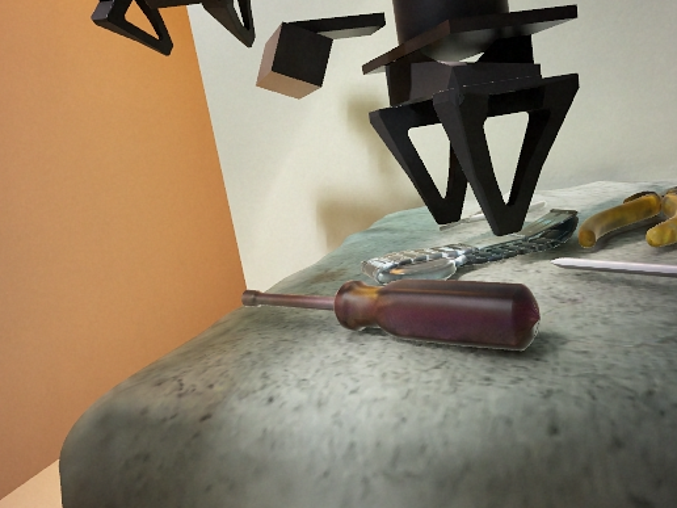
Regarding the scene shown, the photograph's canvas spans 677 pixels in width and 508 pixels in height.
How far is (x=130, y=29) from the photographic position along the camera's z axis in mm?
452

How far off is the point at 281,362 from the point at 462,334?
0.06 m

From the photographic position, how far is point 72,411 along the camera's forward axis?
1776mm

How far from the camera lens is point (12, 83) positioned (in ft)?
5.37

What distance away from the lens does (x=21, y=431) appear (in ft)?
5.26

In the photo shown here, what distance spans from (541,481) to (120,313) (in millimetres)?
2075

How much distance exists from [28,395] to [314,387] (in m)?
1.80

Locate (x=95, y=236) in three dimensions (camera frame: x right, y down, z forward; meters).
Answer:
(-0.899, -0.064, 1.908)

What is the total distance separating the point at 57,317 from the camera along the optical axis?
1.74m

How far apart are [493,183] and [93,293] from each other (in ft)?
6.25

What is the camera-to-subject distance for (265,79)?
0.24 meters

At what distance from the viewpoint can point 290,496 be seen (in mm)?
149

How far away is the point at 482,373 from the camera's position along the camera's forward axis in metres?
0.16

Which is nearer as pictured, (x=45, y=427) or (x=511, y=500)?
(x=511, y=500)

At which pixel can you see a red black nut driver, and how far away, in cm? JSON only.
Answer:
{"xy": [425, 317], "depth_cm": 18.0}

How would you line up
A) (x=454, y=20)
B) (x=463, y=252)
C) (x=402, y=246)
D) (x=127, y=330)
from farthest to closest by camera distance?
(x=127, y=330) > (x=402, y=246) > (x=463, y=252) > (x=454, y=20)

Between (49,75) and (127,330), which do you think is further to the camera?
(127,330)

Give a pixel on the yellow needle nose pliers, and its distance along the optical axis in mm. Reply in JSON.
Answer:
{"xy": [633, 210], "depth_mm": 314}

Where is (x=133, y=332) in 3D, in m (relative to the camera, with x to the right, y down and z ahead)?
(-0.808, 0.308, 2.053)
